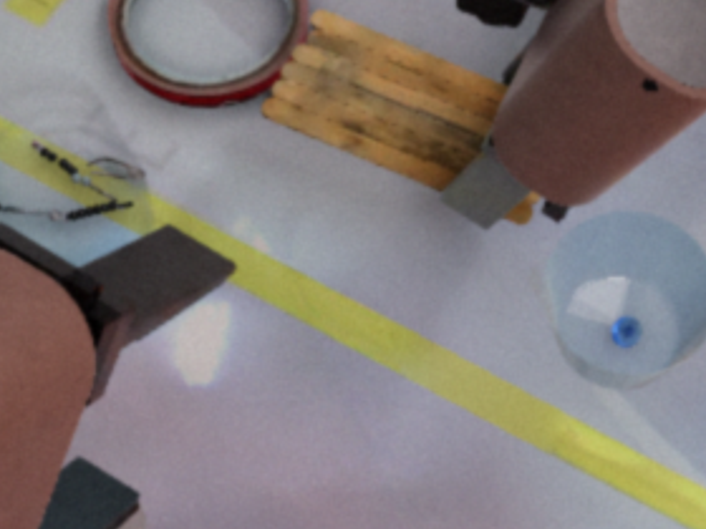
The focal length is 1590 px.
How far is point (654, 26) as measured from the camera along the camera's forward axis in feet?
1.46

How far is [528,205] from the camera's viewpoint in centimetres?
60.7

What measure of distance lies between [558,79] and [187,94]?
0.782ft

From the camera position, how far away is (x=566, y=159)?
48.8 centimetres

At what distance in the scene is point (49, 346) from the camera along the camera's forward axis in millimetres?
329

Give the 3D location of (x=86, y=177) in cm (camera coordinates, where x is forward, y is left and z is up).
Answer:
(66.0, 10.6, 3.6)

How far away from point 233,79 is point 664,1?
0.26 meters

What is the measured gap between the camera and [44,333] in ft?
1.08

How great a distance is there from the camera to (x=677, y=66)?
1.454 ft

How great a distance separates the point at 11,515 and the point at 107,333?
0.135ft

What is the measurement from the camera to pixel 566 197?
505 mm

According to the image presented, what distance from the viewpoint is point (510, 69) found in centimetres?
62.9

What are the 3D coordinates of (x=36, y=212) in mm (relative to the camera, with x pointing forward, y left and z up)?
(655, 125, 21)

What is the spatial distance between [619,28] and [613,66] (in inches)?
0.44
